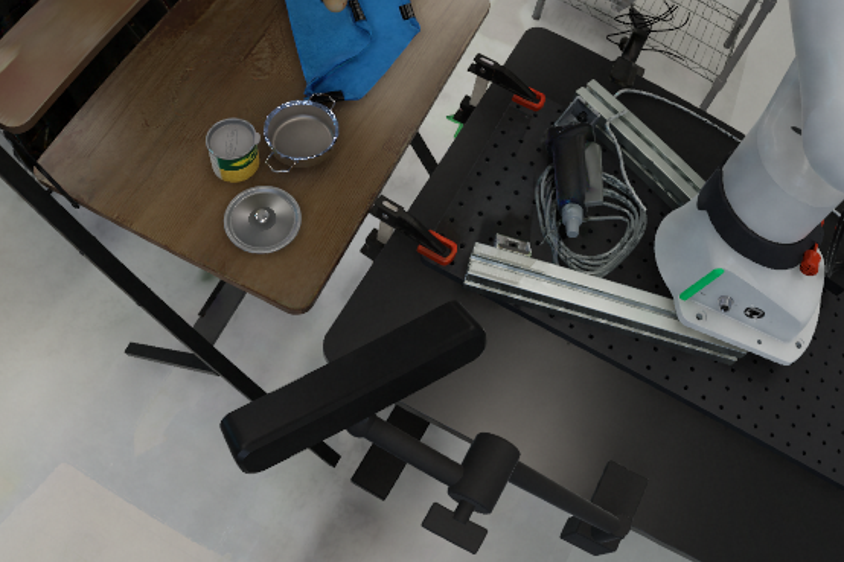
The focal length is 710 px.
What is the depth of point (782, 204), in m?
0.549
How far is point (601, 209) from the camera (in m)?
0.825
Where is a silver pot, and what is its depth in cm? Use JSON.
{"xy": [294, 134], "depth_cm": 95.3}
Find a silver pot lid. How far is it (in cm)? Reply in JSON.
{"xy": [276, 215], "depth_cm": 89.4}
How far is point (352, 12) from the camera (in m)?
1.049
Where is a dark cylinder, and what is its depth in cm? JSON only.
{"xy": [576, 188], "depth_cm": 77.1}
